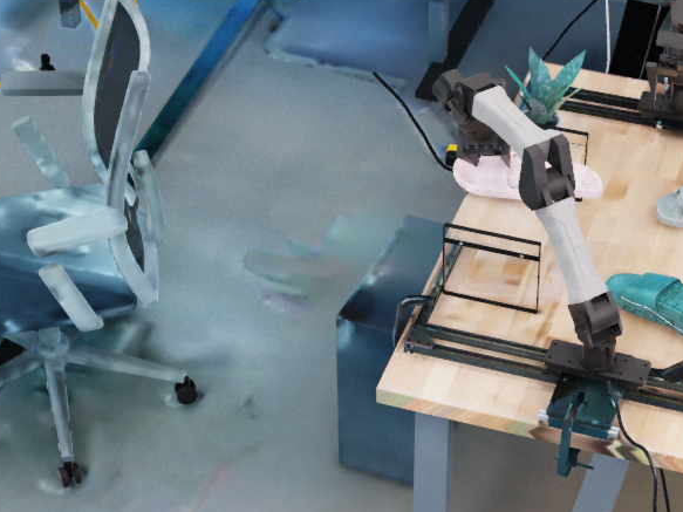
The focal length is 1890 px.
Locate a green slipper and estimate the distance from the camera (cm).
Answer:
(626, 285), 390.0 cm

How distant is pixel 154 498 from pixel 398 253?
2.787 ft

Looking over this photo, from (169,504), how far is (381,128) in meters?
1.693

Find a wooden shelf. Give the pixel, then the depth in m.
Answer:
(500, 214), 3.875 m

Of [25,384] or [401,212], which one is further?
[401,212]

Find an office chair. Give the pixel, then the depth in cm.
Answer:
(41, 285), 453.0 cm

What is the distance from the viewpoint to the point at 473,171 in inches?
156.00

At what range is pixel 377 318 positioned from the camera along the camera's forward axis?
441.6cm

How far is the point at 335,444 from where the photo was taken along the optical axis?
15.673ft

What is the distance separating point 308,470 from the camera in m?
4.707

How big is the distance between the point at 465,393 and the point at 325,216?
6.263ft

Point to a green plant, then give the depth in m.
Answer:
[548,100], 4.190 m

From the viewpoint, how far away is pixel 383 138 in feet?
19.117

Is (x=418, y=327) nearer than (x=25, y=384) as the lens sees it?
Yes

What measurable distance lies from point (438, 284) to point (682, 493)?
108.9 centimetres

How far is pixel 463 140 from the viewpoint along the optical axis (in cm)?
385.0

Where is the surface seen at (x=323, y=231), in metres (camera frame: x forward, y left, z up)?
(5.466, 0.051, 0.071)

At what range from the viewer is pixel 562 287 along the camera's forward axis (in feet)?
12.864

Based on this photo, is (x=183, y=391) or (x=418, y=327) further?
(x=183, y=391)

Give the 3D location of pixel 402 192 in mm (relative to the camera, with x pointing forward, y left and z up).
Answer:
(5608, -181, 188)

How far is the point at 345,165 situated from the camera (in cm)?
571.9
